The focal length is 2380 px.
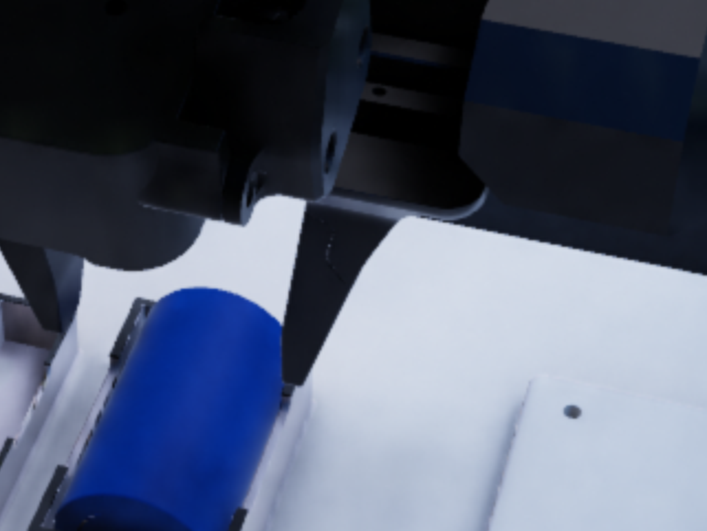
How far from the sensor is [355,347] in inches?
20.42

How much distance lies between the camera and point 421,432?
1.646 feet

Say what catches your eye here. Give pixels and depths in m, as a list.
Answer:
- large blue cylinder [192, 399]: 0.462 m

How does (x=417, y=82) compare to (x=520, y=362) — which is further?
(x=520, y=362)

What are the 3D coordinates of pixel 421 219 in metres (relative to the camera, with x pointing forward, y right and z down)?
(0.548, 0.016, -0.011)

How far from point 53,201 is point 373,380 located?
19.2 cm

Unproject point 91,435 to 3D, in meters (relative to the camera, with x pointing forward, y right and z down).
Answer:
(0.477, -0.052, 0.034)

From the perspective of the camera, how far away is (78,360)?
0.513 m

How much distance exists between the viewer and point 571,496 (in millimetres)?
479

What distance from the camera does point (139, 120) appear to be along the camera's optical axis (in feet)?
1.041

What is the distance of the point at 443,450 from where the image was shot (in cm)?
49.9

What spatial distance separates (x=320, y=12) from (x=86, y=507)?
0.536 feet

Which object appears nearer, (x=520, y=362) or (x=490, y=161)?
(x=490, y=161)

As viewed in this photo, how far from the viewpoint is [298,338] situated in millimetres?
432

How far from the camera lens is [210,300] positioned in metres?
0.481

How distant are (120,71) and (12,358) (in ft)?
0.659
